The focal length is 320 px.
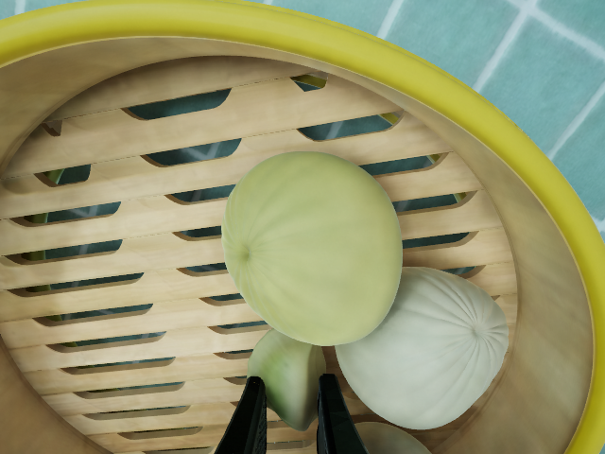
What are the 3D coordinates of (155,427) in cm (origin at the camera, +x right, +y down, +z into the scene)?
(-7.0, 9.5, 15.2)

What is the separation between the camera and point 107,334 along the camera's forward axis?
132 mm

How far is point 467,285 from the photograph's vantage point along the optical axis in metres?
0.089

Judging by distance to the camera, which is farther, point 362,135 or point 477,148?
point 362,135

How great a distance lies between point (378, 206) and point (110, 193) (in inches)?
3.62

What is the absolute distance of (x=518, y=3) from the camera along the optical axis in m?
0.104

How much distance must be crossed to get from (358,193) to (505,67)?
0.088 m

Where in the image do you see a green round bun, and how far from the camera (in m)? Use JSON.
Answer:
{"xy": [339, 256], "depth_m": 0.065}

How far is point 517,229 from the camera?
9.5 centimetres

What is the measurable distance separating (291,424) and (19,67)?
0.398 feet

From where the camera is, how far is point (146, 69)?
9.4 cm

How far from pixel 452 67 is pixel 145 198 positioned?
0.381 feet

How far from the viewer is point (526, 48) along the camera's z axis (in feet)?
0.358

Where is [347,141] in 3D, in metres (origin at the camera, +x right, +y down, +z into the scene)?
(0.014, -0.027, 0.099)

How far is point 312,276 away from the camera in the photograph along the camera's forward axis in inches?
2.60

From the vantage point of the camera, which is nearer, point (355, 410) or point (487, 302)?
point (487, 302)

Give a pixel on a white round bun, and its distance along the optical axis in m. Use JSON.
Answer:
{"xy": [425, 332], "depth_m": 0.079}

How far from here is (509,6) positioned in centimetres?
10.5

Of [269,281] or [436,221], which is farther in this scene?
[436,221]
